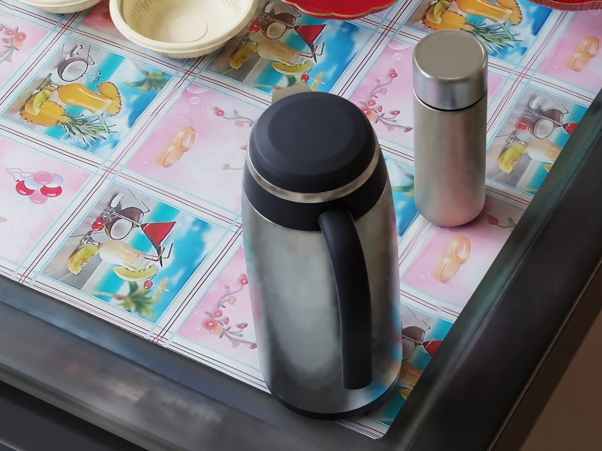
**Question:** Depth reading at the thermos bottle seen at (451,162)?
(A) 0.37 meters
(B) 0.80 meters
(C) 1.72 meters
(D) 3.70 meters
**Answer:** C

**Question:** Depth reading at the spot at pixel (342,192)?
(A) 1.44 meters
(B) 6.01 meters
(C) 2.94 meters
**Answer:** A

**Question:** Depth reading at the spot at pixel (473,124)?
(A) 0.78 meters
(B) 1.69 meters
**Answer:** B

**Question:** Depth reading at the silver thermos jug seen at (336,372)?
(A) 1.60 meters
(B) 6.14 meters
(C) 3.13 meters
**Answer:** A

